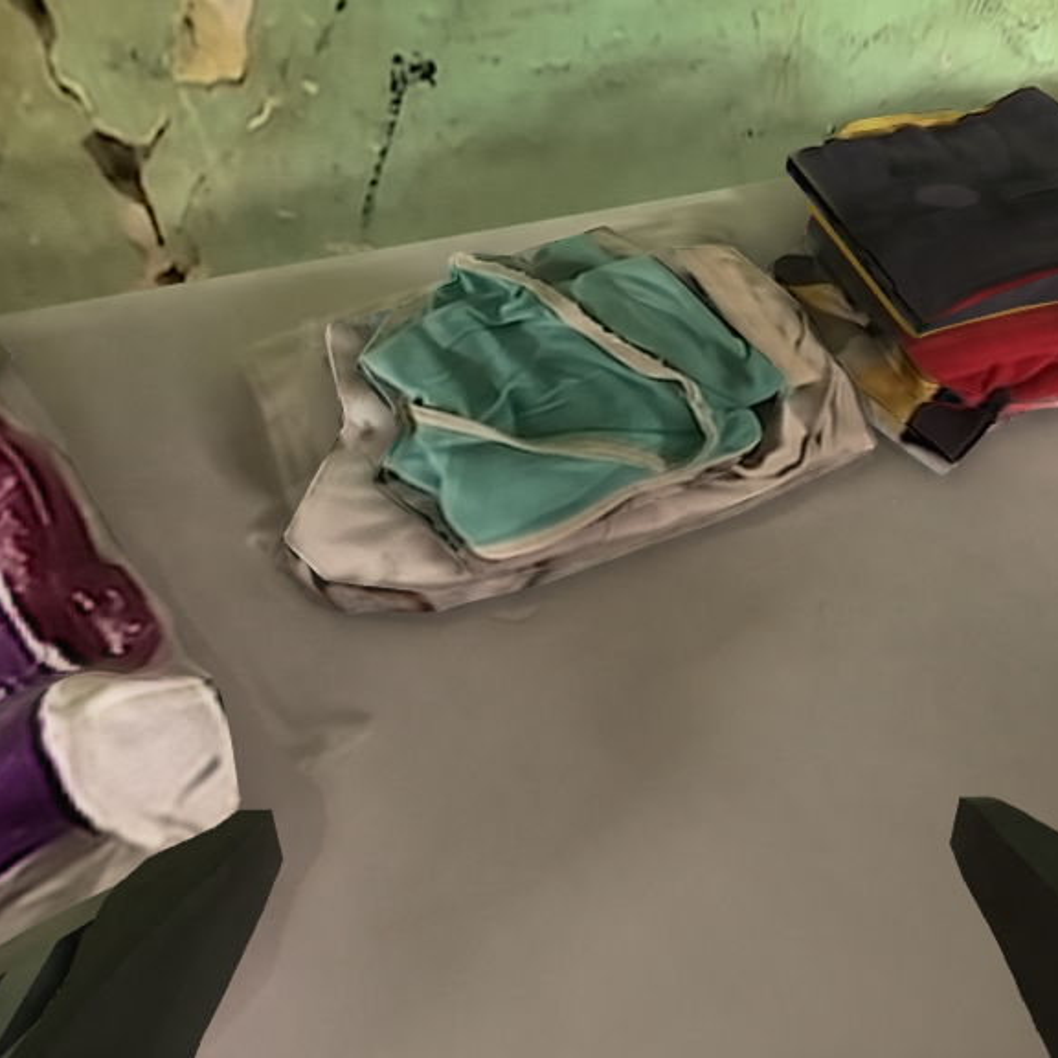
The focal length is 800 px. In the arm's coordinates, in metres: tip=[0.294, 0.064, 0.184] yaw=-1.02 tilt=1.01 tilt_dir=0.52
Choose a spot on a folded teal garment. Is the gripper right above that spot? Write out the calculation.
Folded teal garment: pixel (553, 410)
Where the gripper would land: (599, 993)
Offset right in the picture: about -0.023 m
Offset up in the picture: about 0.205 m
Picture right, in the arm's axes = (cos(yaw), sin(yaw)) = (cos(-1.02), sin(-1.02)) = (0.523, -0.852)
Picture up, in the arm's axes = (-sin(yaw), cos(yaw)) = (0.852, 0.523)
Move = offset right * picture right + offset up * picture up = -0.023 * (0.523, -0.852) + 0.205 * (0.852, 0.523) = (0.163, 0.127) m
Target = tip + move = (0.294, 0.064) + (0.163, 0.127) = (0.457, 0.191) m
Distance to move = sqrt(0.163^2 + 0.127^2) = 0.207 m
Lined up (within 0.02 m)? 0.207 >= 0.02, so no
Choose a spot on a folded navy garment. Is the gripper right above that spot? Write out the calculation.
Folded navy garment: pixel (967, 212)
Where the gripper would land: (599, 993)
Offset right in the picture: about 0.167 m
Offset up in the picture: about 0.316 m
Picture right, in the arm's axes = (cos(yaw), sin(yaw)) = (cos(-1.02), sin(-1.02)) = (0.523, -0.852)
Picture up, in the arm's axes = (-sin(yaw), cos(yaw)) = (0.852, 0.523)
Move = offset right * picture right + offset up * picture up = 0.167 * (0.523, -0.852) + 0.316 * (0.852, 0.523) = (0.357, 0.023) m
Target = tip + move = (0.294, 0.064) + (0.357, 0.023) = (0.651, 0.087) m
Distance to move = sqrt(0.357^2 + 0.023^2) = 0.358 m
Lined up (within 0.02 m)? 0.358 >= 0.02, so no
